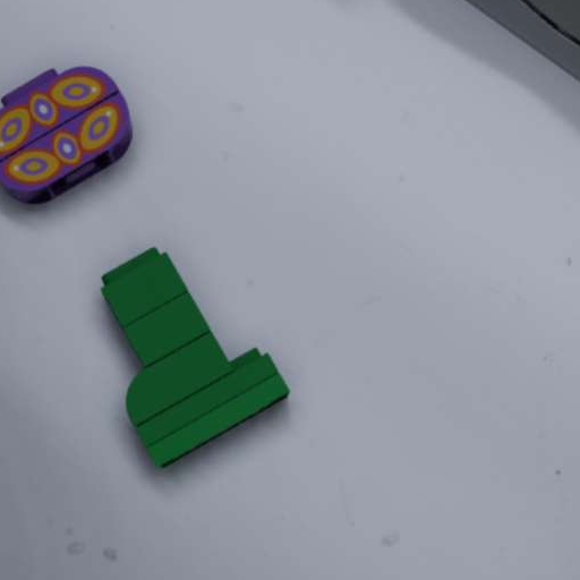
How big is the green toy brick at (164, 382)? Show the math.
Actual size ≈ 4.6 cm
Endpoints: (125, 405), (221, 349)
Apparent size = √((221 - 125)² + (405 - 349)²) = 111 px
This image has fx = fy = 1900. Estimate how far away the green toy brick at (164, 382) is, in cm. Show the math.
Depth = focal length · actual size / apparent size = 1900 · 4.6 / 111 = 78.7 cm
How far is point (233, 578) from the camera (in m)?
0.816
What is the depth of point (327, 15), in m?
0.843
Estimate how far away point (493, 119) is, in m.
0.840
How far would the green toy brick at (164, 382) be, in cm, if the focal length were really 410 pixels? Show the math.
Depth = focal length · actual size / apparent size = 410 · 4.6 / 111 = 17.0 cm
